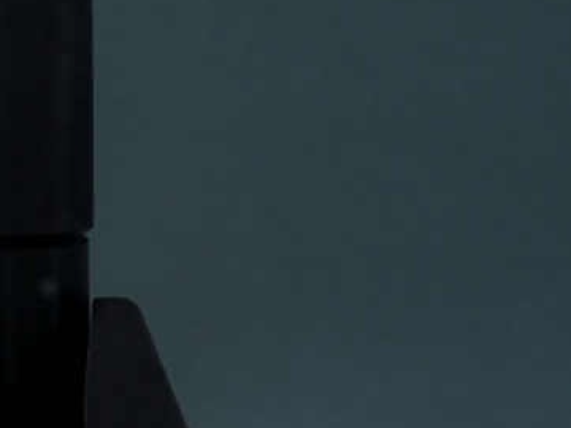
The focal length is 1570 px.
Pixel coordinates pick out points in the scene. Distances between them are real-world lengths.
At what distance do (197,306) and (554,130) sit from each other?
37 mm

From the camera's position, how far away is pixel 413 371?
0.489 feet

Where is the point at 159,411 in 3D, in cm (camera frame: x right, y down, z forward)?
(-0.8, 1.3, 10.0)

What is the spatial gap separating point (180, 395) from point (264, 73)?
3.1 cm

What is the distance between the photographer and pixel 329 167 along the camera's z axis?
146 millimetres

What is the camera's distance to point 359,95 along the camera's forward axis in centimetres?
14.6

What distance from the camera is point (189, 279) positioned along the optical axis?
0.480ft

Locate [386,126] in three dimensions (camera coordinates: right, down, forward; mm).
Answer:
(9, -8, 146)

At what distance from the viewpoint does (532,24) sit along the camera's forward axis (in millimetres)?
147

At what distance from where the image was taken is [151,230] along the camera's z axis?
145 millimetres

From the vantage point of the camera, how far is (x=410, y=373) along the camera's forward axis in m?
0.149

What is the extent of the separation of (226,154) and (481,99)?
0.024 m

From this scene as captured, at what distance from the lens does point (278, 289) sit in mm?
147

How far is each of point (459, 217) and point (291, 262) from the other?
0.053 feet

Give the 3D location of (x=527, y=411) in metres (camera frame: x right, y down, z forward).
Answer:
(0.023, 0.019, 0.150)

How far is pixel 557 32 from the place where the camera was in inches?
5.78
